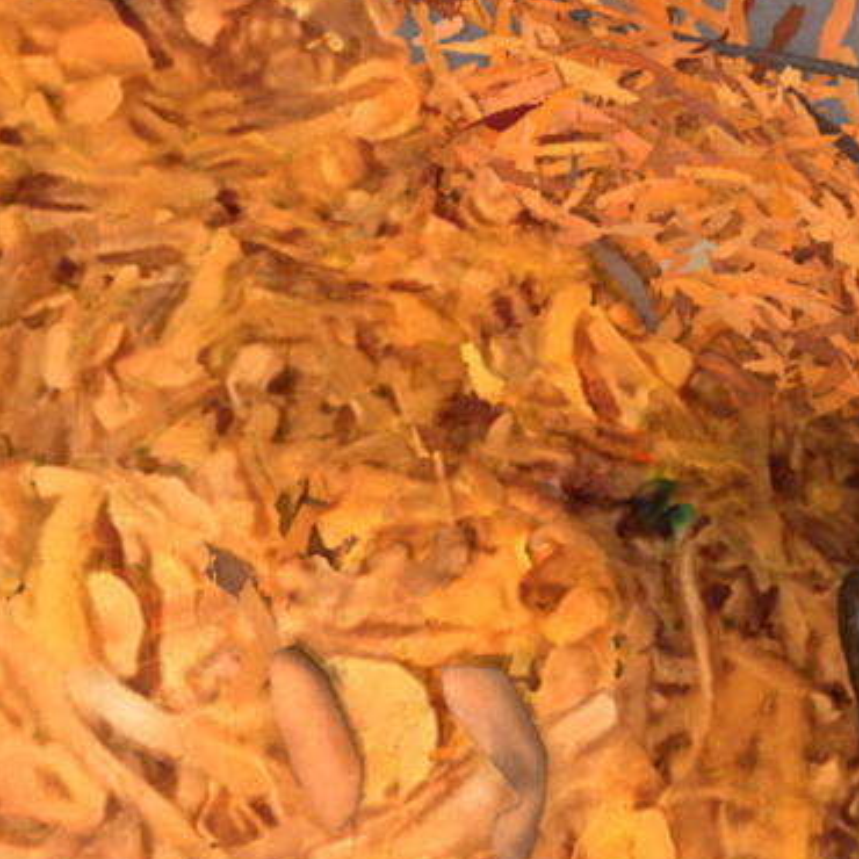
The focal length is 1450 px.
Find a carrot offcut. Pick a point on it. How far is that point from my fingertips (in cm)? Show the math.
Where the fingertips would meet: pixel (267, 484), depth: about 13.5 cm
Carrot offcut: pixel (333, 744), depth: about 44.0 cm
Forward = object depth - fingertip depth = 44.0 - 13.5 = 30.5 cm
Right of the fingertips: about 2.2 cm
Down from the fingertips: about 9.4 cm
Total distance = sqrt(forward^2 + right^2 + down^2) = sqrt(30.5^2 + 2.2^2 + 9.4^2) = 32.0 cm
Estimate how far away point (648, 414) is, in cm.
59.2
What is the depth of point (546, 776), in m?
0.437
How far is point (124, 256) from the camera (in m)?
0.625
